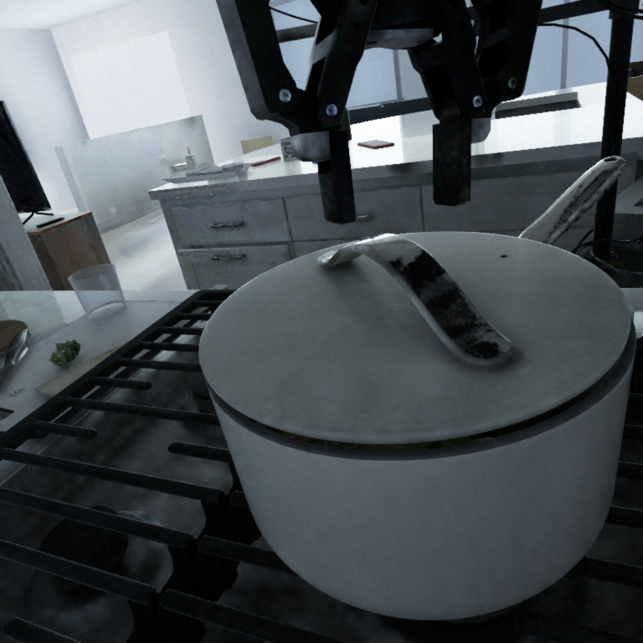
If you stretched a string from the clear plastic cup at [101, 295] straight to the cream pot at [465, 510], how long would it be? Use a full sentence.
From the clear plastic cup at [101, 295] to the cream pot at [465, 510] it is 67.9 cm.
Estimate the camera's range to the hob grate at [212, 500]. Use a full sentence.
From where the picture was taken, the hob grate at [212, 500] is about 31.4 cm away.
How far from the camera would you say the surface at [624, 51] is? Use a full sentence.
The estimated depth of the surface at [624, 51] from the camera is 88.1 cm.
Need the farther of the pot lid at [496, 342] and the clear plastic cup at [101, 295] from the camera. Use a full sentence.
Between the pot lid at [496, 342] and the clear plastic cup at [101, 295], the object deeper in the scene is the clear plastic cup.
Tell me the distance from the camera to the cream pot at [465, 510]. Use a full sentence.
The distance from the camera to the cream pot at [465, 510] is 16.6 cm.
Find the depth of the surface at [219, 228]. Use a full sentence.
The depth of the surface at [219, 228] is 193.0 cm.
